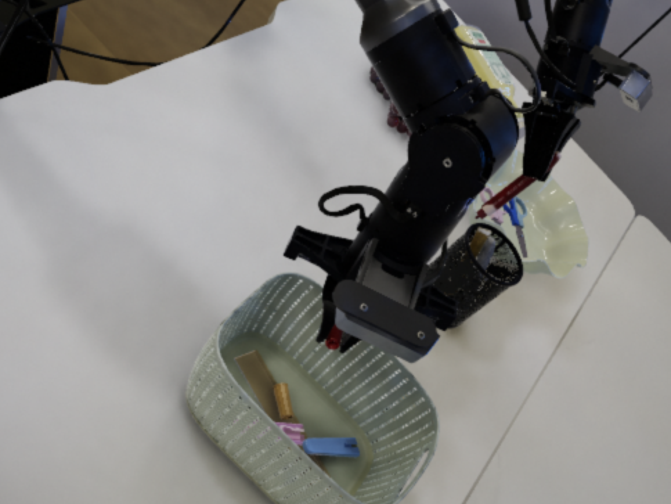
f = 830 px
Let me know the depth of the green basket located at x=216, y=403. (Unit: centimeters) I'd say 67.1 cm.
Let me know the depth of pixel x=439, y=344. (Unit: centimeters) I'd say 95.0 cm.
Let me know the depth of the brown ruler located at x=260, y=388. (Unit: centimeters) I'd say 77.0 cm.
Let me know the depth of the dark red tube located at x=522, y=180. (Unit: centimeters) I'd say 87.0 cm.
Let me know the depth of the blue scissors located at x=519, y=222. (Unit: centimeters) I'd say 115.9 cm.
